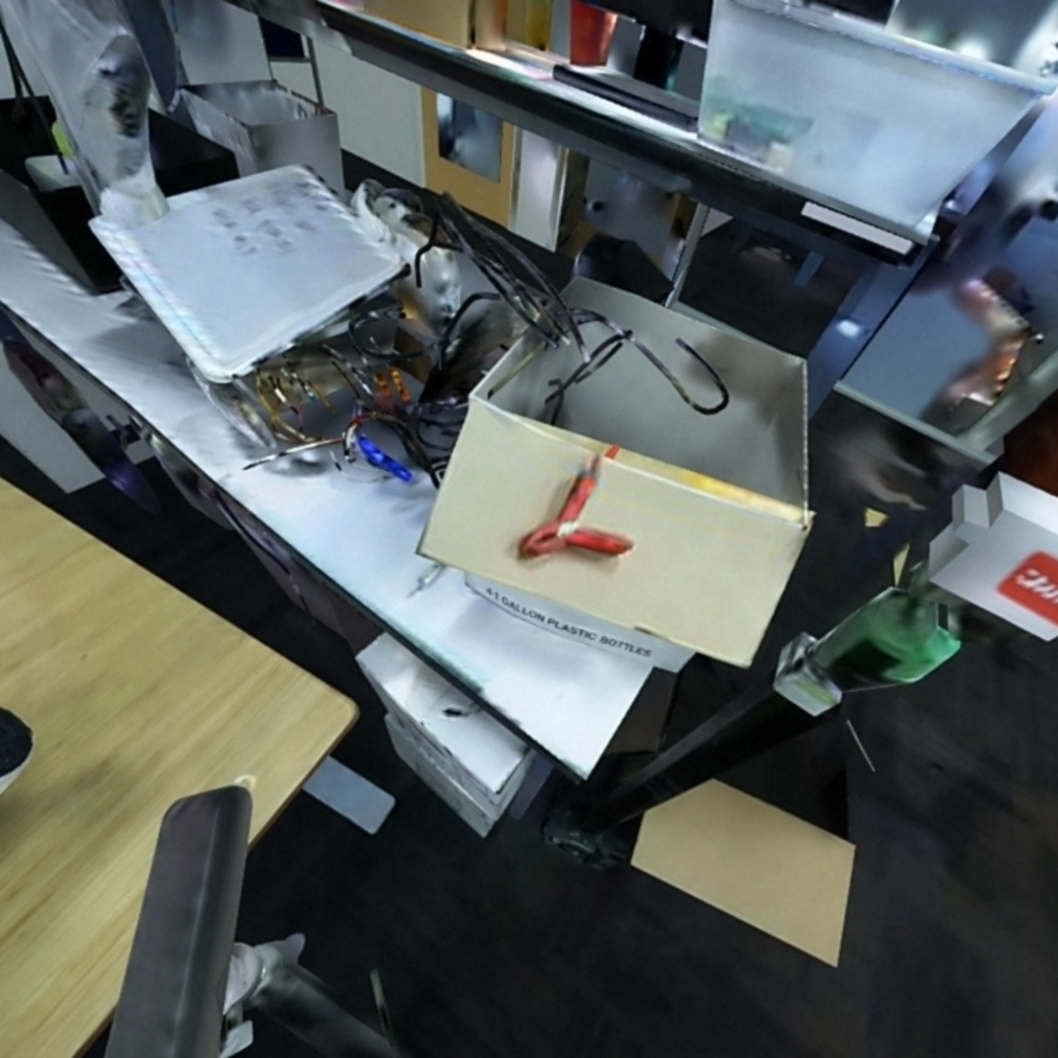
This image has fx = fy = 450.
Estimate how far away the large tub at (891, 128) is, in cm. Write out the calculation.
True size ≈ 35.0 cm
Edge pixels: (704, 73), (986, 155)
Size in the image = √((986 - 704)² + (155 - 73)²) = 294 px
Depth = focal length · true size / size in the image = 450 · 35.0 / 294 = 53.6 cm
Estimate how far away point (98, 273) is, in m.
0.859
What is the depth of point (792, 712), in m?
0.408
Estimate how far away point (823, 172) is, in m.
0.586
